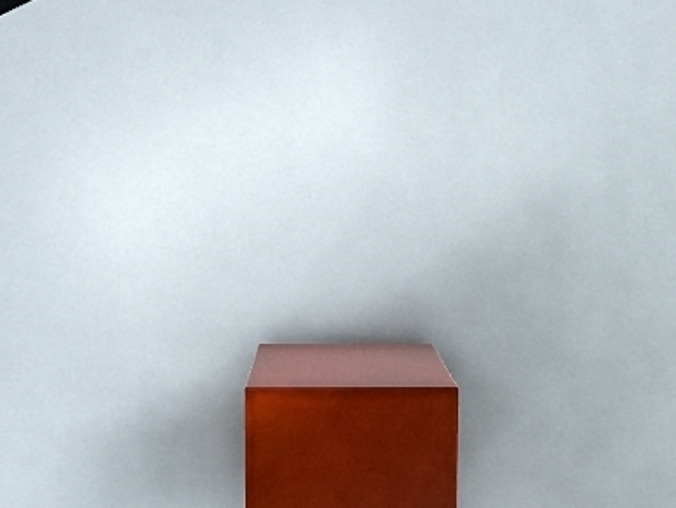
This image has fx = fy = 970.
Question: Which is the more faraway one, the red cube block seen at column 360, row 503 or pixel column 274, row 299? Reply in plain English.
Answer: Of the pair the red cube block seen at column 360, row 503 and pixel column 274, row 299, the one farther out is pixel column 274, row 299.

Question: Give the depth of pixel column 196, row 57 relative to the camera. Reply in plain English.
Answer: In camera coordinates, pixel column 196, row 57 has a depth of 271mm.

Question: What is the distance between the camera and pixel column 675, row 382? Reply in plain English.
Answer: The depth of pixel column 675, row 382 is 285mm.

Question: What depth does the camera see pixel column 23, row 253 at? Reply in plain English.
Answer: The depth of pixel column 23, row 253 is 276mm.

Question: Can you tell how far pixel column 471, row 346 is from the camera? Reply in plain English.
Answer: The camera is separated from pixel column 471, row 346 by 282mm.

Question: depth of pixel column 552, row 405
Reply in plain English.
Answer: Looking through the camera, pixel column 552, row 405 is about 285mm away.

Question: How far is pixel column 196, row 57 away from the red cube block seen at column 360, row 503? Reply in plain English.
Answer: Pixel column 196, row 57 and the red cube block seen at column 360, row 503 sit about 129mm from each other.

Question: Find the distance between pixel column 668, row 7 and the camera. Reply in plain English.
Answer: The camera is separated from pixel column 668, row 7 by 273mm.

